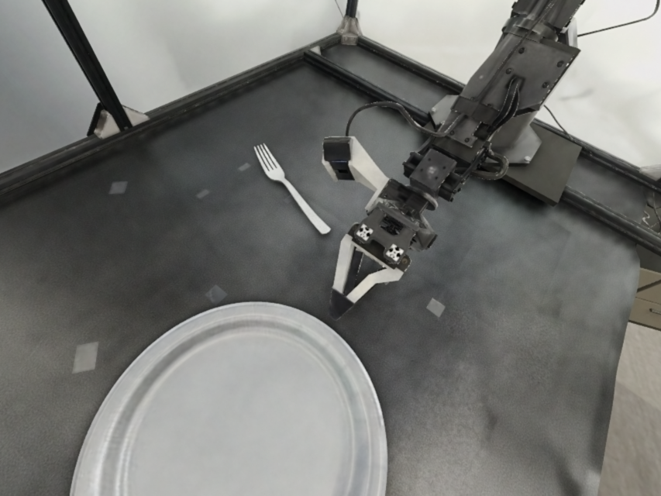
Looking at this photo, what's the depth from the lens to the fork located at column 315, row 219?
Approximately 0.416 m
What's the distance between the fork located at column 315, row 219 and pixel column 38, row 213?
Approximately 0.360 m
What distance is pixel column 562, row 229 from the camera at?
Approximately 0.476 m
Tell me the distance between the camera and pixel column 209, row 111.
Approximately 0.522 m
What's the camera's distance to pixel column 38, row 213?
Approximately 0.368 m
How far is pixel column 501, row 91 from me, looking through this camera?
Approximately 0.257 m
